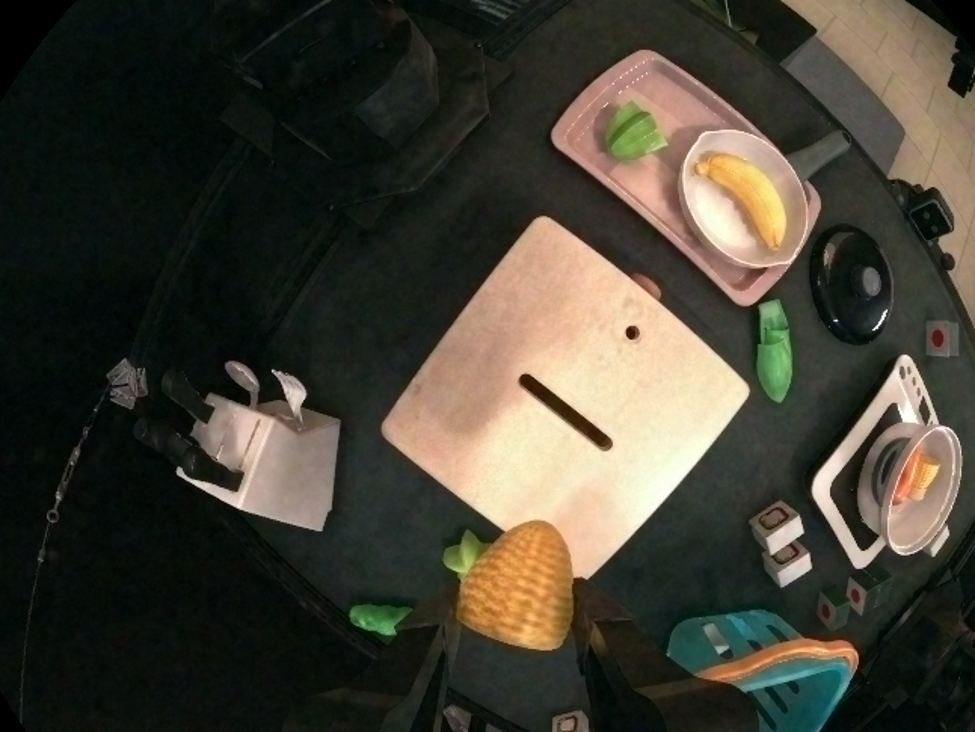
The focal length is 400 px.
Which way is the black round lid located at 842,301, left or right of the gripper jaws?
right

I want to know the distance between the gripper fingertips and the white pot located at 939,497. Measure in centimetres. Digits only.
41.7

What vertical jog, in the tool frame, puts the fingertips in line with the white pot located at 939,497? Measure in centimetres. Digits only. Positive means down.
+4.9

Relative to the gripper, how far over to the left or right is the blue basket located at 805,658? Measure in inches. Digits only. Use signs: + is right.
+8.9

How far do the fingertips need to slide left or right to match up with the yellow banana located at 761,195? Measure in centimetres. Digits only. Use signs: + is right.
+19.2

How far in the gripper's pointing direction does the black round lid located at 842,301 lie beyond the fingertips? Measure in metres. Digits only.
0.167

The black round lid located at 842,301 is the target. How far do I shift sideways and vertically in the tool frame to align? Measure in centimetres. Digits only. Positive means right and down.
(+29.3, -11.2)

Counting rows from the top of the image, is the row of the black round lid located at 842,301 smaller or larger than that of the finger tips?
smaller

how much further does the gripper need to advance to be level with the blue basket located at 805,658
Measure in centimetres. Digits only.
3.9

